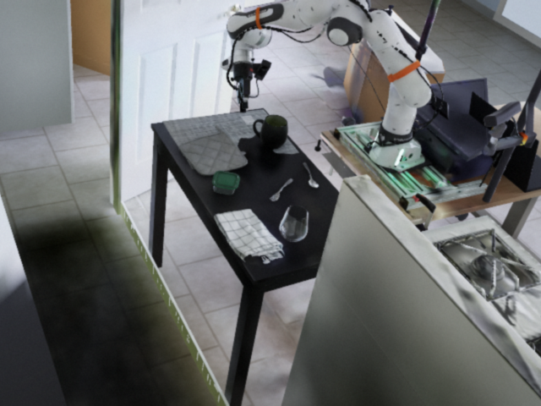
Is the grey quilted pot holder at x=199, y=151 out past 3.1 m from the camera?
no

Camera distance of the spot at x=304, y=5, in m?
about 2.17 m

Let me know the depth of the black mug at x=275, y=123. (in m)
about 2.51 m

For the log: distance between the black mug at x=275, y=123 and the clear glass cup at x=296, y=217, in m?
about 0.55 m

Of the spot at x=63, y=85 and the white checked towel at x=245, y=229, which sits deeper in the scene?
the spot at x=63, y=85

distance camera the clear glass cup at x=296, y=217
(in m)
about 2.10 m

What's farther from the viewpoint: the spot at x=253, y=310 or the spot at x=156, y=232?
the spot at x=156, y=232

